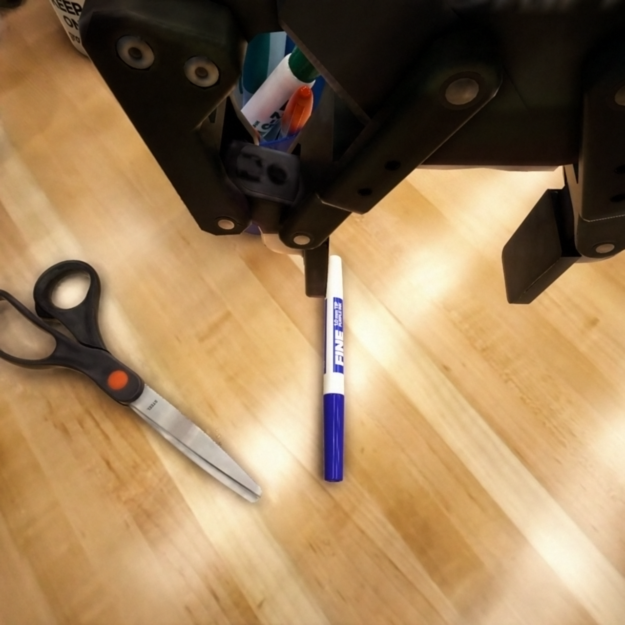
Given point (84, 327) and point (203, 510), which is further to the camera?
point (84, 327)

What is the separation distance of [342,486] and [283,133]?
7.44 inches

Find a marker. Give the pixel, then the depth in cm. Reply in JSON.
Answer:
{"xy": [336, 376], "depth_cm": 26.8}

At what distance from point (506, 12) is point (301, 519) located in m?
0.240

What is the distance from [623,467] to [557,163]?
24.1 cm

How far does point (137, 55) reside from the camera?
0.071 m

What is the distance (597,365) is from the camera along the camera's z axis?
11.36 inches

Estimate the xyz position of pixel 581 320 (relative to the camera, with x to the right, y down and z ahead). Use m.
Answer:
(0.171, 0.005, 0.300)

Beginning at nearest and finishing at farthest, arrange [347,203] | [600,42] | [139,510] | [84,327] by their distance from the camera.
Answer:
1. [600,42]
2. [347,203]
3. [139,510]
4. [84,327]

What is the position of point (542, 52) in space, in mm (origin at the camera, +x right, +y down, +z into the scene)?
(34, -39, 71)

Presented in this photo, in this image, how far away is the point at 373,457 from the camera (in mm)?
263

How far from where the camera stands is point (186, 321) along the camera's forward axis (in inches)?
11.43

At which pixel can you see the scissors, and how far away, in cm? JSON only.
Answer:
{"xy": [93, 352], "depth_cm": 26.4}

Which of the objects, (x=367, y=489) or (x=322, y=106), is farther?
(x=367, y=489)

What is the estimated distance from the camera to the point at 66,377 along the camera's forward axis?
0.900 feet

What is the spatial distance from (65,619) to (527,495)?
24.2cm

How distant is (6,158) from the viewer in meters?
0.334

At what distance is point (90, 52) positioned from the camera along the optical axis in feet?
0.234

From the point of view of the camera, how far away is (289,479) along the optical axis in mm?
257
